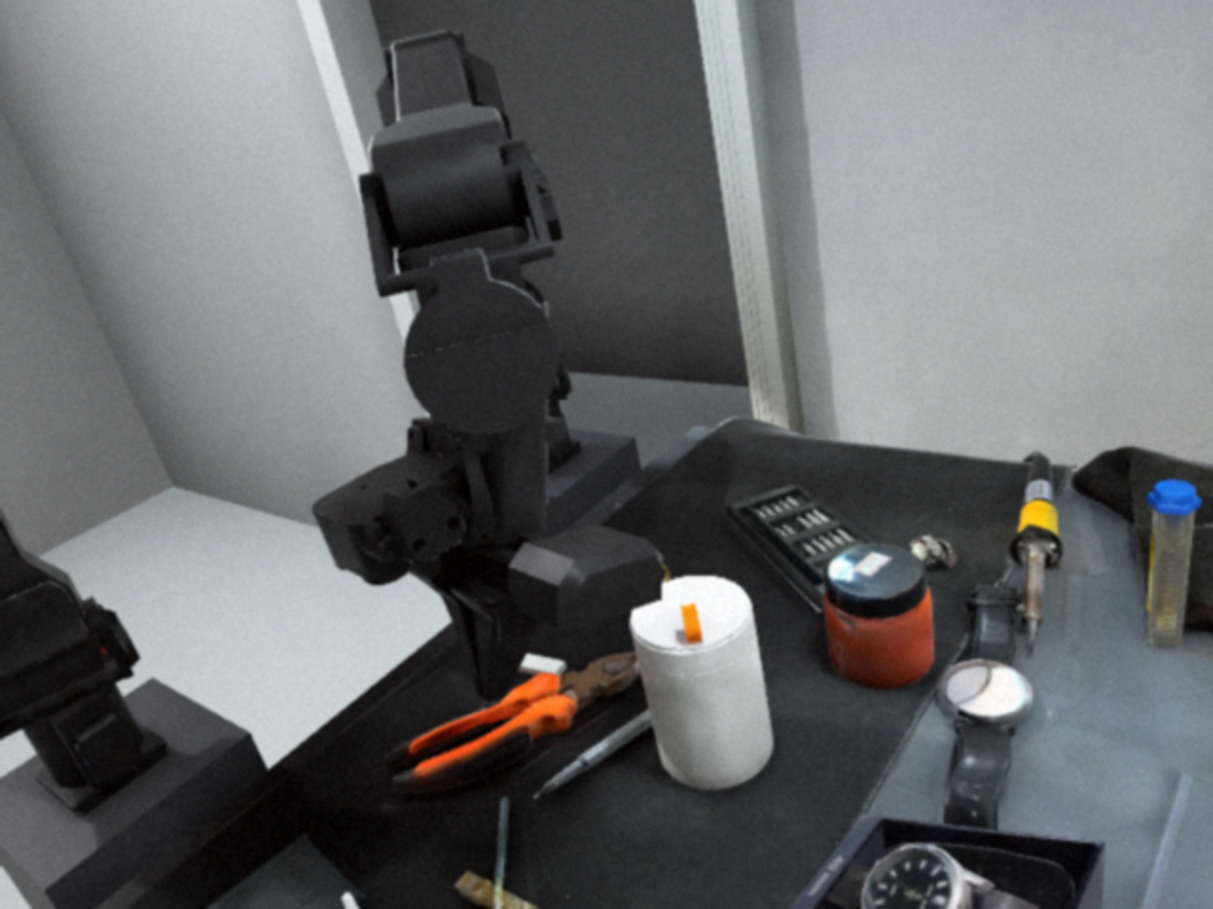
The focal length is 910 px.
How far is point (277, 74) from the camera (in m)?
1.91
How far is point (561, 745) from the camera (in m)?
0.54
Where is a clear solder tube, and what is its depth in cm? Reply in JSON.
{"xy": [1168, 588], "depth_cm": 50.1}
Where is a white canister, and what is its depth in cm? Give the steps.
Location: (715, 707)
Opposite edges: (650, 709), (765, 691)
Size in pixels = sqrt((765 - 650)^2 + (709 - 691)^2) = 116 px
Physical size: about 6.2 cm
Depth = focal length * physical size / size in pixels = 910 * 6.2 / 116 = 48.6 cm
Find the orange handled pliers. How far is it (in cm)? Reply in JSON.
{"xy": [565, 694], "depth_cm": 56.5}
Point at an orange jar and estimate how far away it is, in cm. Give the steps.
Location: (863, 642)
Opposite edges: (828, 642), (933, 636)
Size in pixels = sqrt((933 - 828)^2 + (642 - 636)^2) = 105 px
Physical size: about 6.0 cm
Depth = focal length * physical size / size in pixels = 910 * 6.0 / 105 = 52.0 cm
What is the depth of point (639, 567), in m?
0.39
